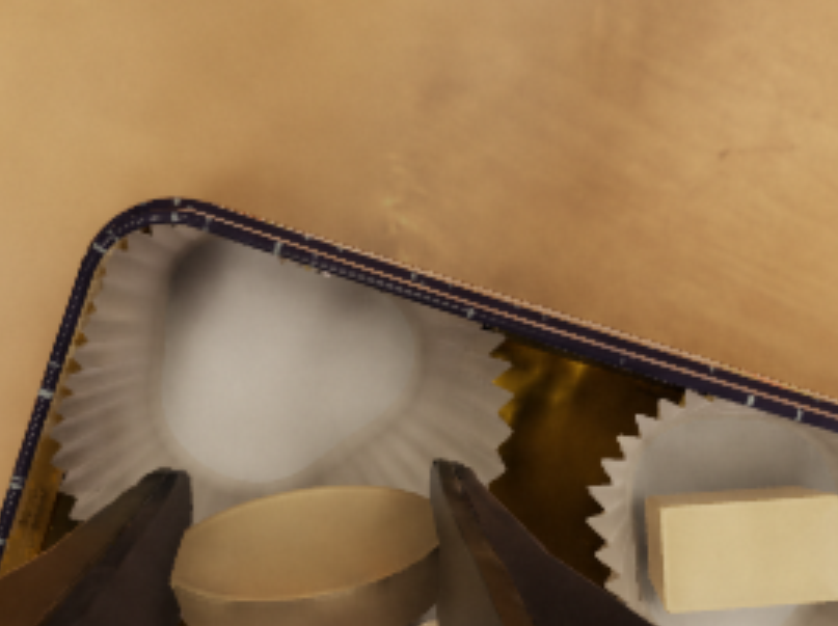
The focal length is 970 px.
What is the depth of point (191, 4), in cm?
19.9
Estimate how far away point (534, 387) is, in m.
0.20
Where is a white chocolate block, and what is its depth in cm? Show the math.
Location: (711, 552)
Endpoints: (742, 489), (750, 607)
Size in pixels = sqrt((750 - 742)^2 + (607 - 489)^2) = 118 px
Actual size ≈ 2.2 cm
Depth = focal length * actual size / size in pixels = 970 * 2.2 / 118 = 18.1 cm
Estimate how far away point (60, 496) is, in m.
0.20
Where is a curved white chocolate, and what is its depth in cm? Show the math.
Location: (281, 608)
Endpoints: (172, 574), (439, 574)
Size in pixels = 439 - 172 = 267 px
Actual size ≈ 3.7 cm
Depth = focal length * actual size / size in pixels = 970 * 3.7 / 267 = 13.4 cm
